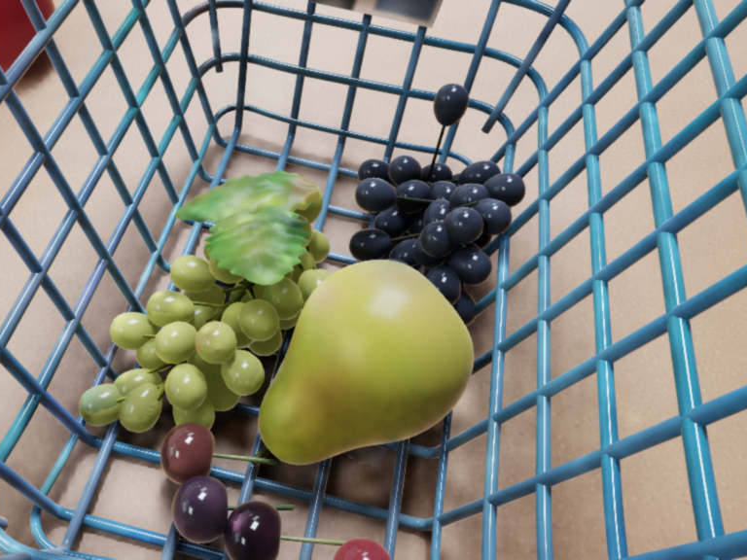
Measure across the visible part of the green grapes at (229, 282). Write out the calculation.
True span ≈ 12.1 cm
Endpoints: (146, 430), (292, 173)
Span in pixels = sqrt((292 - 146)^2 + (430 - 173)^2) = 296 px
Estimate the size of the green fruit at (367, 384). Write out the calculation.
True span ≈ 7.4 cm
Endpoints: (337, 454), (418, 271)
Span in pixels = sqrt((418 - 337)^2 + (454 - 271)^2) = 200 px
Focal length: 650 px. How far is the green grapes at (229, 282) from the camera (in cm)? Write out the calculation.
Depth = focal length * true span / span in pixels = 650 * 12.1 / 296 = 26.6 cm
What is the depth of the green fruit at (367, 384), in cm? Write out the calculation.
Depth = focal length * true span / span in pixels = 650 * 7.4 / 200 = 24.1 cm
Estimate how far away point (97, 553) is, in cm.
24.0
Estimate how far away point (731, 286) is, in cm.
15.8
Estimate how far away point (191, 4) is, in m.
0.449
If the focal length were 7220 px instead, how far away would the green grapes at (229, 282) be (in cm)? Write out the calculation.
Depth = focal length * true span / span in pixels = 7220 * 12.1 / 296 = 295.1 cm
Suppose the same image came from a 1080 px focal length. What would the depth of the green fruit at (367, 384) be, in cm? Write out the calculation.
Depth = focal length * true span / span in pixels = 1080 * 7.4 / 200 = 40.0 cm
